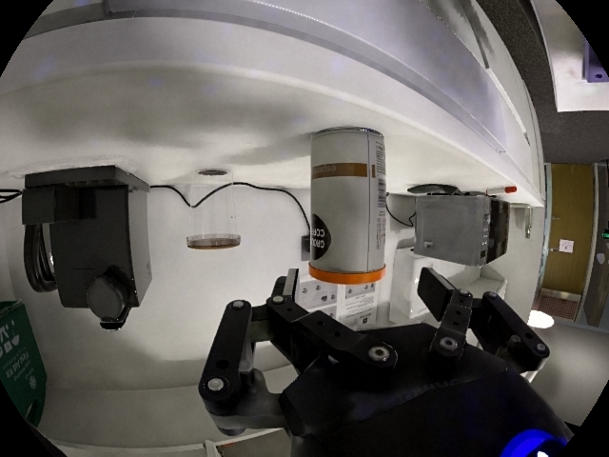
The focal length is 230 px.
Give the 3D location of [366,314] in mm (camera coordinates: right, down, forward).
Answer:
(276, 381, 964)

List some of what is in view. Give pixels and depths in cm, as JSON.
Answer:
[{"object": "white canister", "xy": [337, 178], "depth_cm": 18.6}, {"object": "clear cup", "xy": [207, 232], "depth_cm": 36.0}, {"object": "black coffee machine", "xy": [118, 245], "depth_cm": 30.3}]

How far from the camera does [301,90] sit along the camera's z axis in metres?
0.120

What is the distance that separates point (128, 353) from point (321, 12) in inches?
34.45

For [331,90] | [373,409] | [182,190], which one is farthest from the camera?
[182,190]

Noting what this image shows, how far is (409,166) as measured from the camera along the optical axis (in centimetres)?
33.8

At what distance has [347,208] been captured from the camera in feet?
0.607

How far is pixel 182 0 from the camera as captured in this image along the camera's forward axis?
7.6 centimetres

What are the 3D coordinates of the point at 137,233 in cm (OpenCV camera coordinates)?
(-32.2, 1.0, 37.2)

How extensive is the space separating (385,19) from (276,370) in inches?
37.72

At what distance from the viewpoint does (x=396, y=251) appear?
39.74 inches

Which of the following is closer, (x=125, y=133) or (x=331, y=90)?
(x=331, y=90)

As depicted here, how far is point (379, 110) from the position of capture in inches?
5.68

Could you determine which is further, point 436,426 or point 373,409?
point 373,409

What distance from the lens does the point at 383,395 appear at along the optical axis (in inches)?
2.13

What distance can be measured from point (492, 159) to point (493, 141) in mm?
70

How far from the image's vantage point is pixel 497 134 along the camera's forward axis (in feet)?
0.950

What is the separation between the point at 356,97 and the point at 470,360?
0.152 meters
